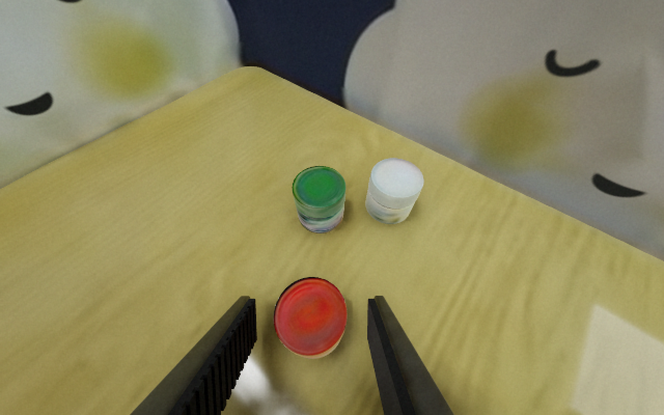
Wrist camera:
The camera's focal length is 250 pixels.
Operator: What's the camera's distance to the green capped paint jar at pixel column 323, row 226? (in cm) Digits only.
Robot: 16.2
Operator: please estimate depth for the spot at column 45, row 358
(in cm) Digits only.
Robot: 13.0
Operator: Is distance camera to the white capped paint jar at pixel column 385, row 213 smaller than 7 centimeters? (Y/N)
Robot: N
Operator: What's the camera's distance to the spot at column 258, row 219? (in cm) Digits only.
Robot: 17.7
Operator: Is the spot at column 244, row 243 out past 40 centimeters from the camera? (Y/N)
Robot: N
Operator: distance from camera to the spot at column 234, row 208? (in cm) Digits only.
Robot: 18.2
